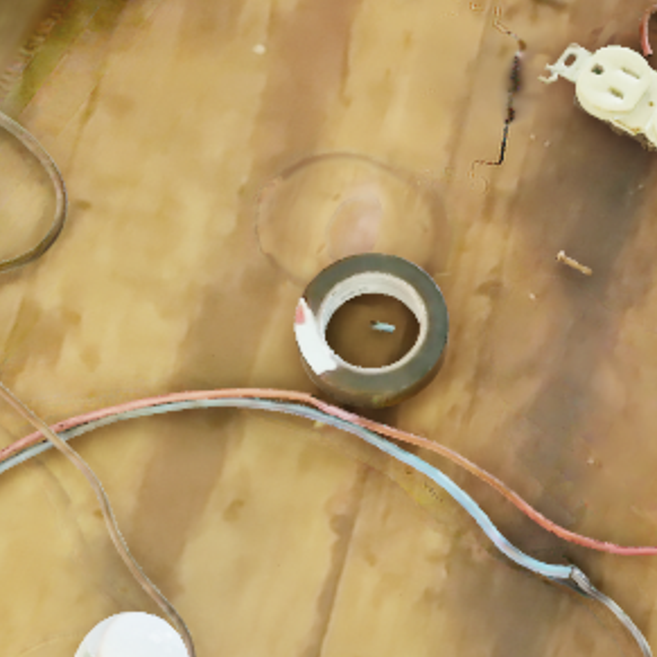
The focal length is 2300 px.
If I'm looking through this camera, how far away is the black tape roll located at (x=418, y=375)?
998 mm.
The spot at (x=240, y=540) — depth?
990 mm.
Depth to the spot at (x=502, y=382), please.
1014 mm.
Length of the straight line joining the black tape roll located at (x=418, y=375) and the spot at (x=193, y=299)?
113 mm.
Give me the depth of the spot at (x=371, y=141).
1064 mm.
